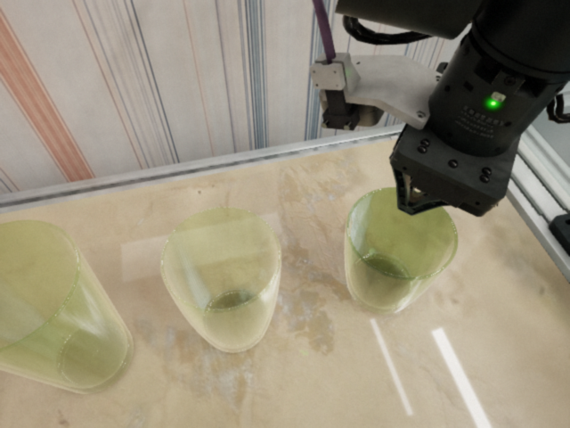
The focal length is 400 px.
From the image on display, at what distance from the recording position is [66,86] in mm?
395

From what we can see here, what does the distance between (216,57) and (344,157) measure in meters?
0.178

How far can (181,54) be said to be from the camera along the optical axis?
40.0 centimetres

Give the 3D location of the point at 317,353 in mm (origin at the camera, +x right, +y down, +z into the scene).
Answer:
(27, 118, 338)

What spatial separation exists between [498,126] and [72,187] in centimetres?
45.3

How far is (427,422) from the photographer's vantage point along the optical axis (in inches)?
12.19

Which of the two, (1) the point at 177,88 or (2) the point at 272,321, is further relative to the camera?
(1) the point at 177,88

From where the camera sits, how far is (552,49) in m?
0.175

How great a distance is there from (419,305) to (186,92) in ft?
1.061

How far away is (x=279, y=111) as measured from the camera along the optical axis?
19.32 inches

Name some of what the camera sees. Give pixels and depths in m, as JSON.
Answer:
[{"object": "green cup", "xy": [376, 278], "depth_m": 0.287}]

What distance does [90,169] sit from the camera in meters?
0.486

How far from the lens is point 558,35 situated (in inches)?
6.69

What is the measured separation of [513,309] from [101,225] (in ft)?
1.329

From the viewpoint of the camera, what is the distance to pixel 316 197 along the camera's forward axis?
1.423 feet

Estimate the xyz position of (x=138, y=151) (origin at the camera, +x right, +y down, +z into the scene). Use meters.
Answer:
(-0.177, -0.076, 0.482)

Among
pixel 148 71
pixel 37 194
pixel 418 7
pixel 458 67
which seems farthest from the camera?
pixel 37 194

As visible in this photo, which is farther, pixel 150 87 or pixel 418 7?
pixel 150 87
